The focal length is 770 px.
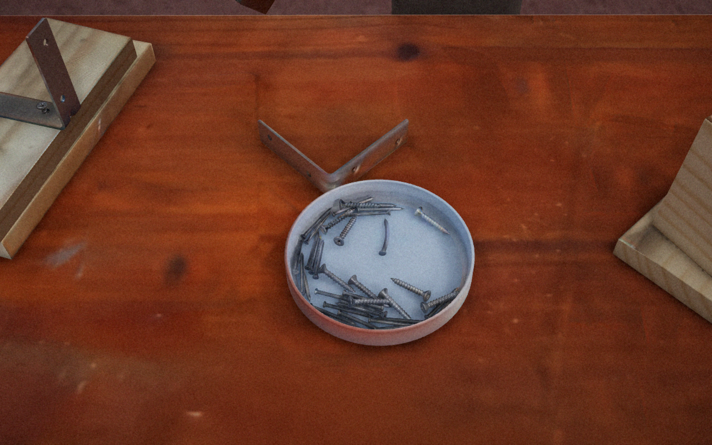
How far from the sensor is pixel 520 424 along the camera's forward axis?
34.5 cm

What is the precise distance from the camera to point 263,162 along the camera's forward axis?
1.473 ft

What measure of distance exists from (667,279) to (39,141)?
0.335 metres

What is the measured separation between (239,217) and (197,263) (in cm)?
3.6

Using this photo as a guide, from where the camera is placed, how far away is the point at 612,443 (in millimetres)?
339

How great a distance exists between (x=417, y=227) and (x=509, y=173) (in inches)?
2.68

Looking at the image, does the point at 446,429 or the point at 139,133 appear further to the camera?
the point at 139,133

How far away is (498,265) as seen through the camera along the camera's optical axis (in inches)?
15.76

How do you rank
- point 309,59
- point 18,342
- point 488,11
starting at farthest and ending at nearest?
point 488,11, point 309,59, point 18,342

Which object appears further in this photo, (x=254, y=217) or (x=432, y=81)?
(x=432, y=81)

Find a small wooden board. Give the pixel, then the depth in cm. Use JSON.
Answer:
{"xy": [85, 138], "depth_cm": 44.7}

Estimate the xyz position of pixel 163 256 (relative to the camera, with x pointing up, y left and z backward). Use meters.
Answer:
(-0.018, 0.101, -0.408)

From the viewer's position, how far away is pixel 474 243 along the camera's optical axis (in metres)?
0.409

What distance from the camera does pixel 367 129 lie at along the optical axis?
0.465 m

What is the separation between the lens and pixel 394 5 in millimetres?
857

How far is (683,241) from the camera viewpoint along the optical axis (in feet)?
1.244

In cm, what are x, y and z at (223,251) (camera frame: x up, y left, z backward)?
(-1.5, 7.0, -40.9)

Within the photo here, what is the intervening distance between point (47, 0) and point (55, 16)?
1.578 meters
